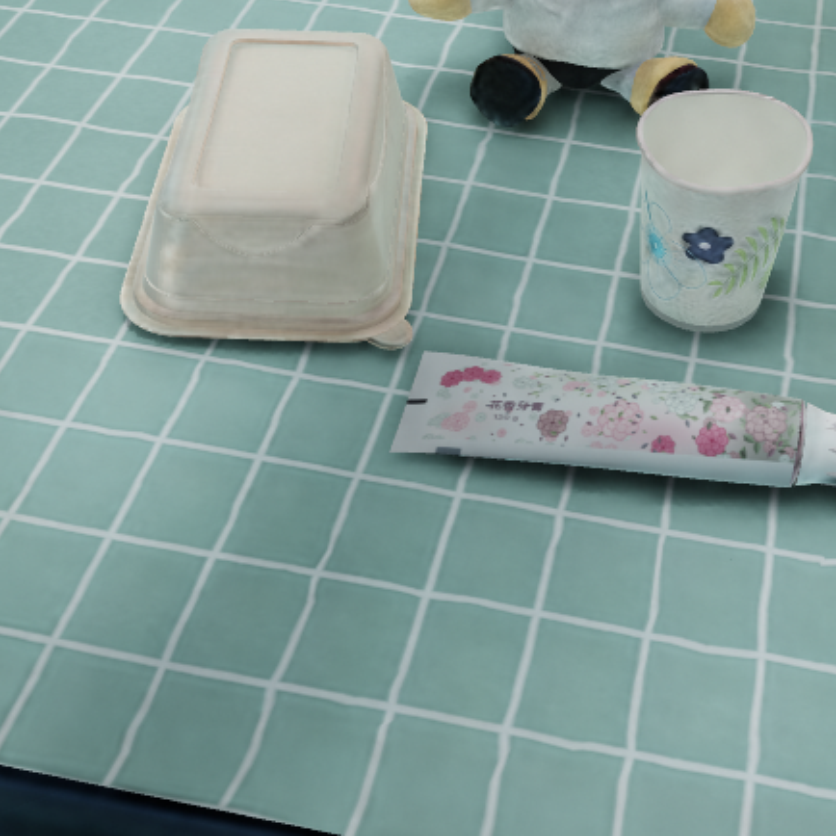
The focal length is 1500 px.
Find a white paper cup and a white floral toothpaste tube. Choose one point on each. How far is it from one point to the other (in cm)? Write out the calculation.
White paper cup: at (723, 191), depth ≈ 58.1 cm
White floral toothpaste tube: at (756, 444), depth ≈ 55.4 cm
Gap across the image ≈ 9.5 cm
Depth gap = 58.1 - 55.4 = 2.7 cm
Straight-line distance = √(gap across the image² + depth gap²) = √(9.5² + 2.7²) = 9.9 cm
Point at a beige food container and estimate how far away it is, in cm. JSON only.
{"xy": [284, 145], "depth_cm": 64.0}
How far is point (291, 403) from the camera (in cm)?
59.8
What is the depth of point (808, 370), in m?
0.627
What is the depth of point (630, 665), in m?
0.509
